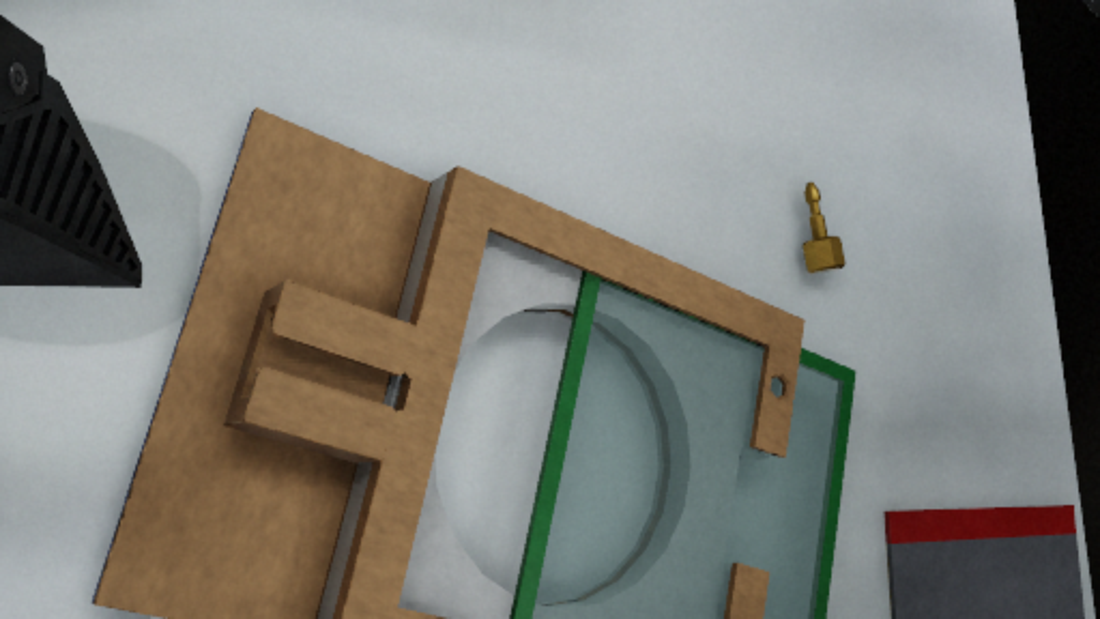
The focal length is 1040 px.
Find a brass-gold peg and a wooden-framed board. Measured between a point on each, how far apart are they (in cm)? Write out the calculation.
Brass-gold peg: pixel (828, 252), depth: about 41.1 cm
Wooden-framed board: pixel (329, 314), depth: about 28.8 cm
Offset in the image plane: about 17.2 cm
Depth offset = 41.1 - 28.8 = 12.3 cm
Total distance = sqrt(offset in the image plane^2 + depth offset^2) = sqrt(17.2^2 + 12.3^2) = 21.1 cm
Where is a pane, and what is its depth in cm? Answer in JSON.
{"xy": [619, 508], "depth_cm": 33.3}
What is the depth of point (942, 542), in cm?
43.6
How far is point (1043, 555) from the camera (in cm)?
47.0
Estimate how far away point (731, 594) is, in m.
0.35
